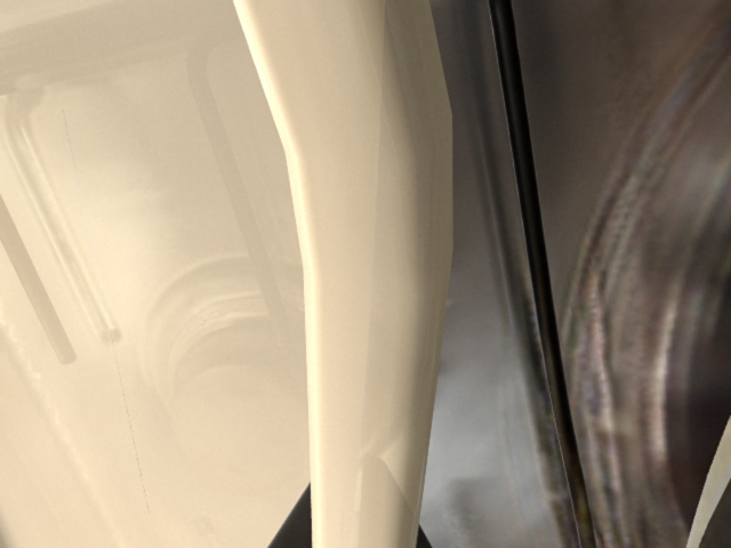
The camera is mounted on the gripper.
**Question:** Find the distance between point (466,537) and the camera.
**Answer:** 9.6 inches

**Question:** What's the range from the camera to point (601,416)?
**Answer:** 8.3 inches

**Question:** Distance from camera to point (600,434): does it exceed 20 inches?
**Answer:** no

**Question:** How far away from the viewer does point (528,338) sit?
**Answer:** 8.0 inches

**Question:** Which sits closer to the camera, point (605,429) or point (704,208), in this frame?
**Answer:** point (704,208)

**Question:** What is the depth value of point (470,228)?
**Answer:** 7.5 inches

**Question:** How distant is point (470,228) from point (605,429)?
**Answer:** 3.1 inches

